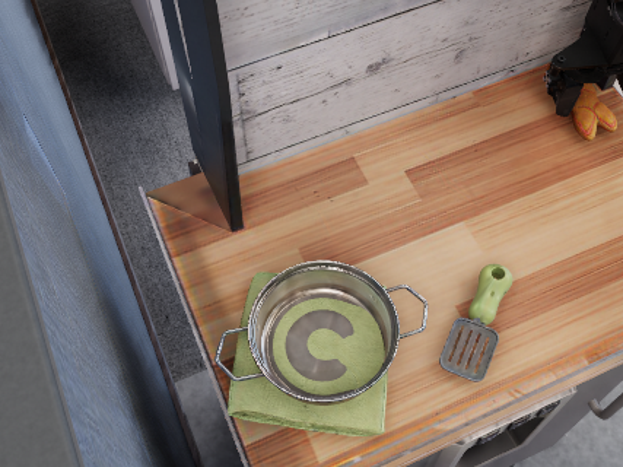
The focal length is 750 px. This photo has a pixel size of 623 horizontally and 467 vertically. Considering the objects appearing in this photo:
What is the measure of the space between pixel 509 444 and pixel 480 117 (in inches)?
14.12

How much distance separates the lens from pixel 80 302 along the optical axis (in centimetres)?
49.1

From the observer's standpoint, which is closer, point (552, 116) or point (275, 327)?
point (275, 327)

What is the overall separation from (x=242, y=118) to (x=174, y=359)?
2.139 ft

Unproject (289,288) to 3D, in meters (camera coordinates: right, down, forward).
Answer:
(-0.016, 0.039, 0.533)

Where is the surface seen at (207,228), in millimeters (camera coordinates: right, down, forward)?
(-80, -4, 581)

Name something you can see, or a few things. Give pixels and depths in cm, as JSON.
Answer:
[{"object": "silver metal pot", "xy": [270, 307], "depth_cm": 53.0}, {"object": "spatula", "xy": [489, 283], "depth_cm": 53.5}]

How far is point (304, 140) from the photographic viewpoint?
1.982 feet

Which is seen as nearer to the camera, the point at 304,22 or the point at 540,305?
the point at 304,22

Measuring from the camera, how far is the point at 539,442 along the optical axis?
3.047 feet

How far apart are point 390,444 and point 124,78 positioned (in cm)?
107.3

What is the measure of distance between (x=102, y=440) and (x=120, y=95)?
1090mm

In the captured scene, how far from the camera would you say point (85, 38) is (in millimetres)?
1447

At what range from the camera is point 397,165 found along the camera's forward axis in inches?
23.95

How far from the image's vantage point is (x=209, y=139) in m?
0.528

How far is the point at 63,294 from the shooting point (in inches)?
16.97

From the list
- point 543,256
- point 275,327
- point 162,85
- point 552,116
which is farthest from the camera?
point 162,85

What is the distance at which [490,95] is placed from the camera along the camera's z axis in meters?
0.643
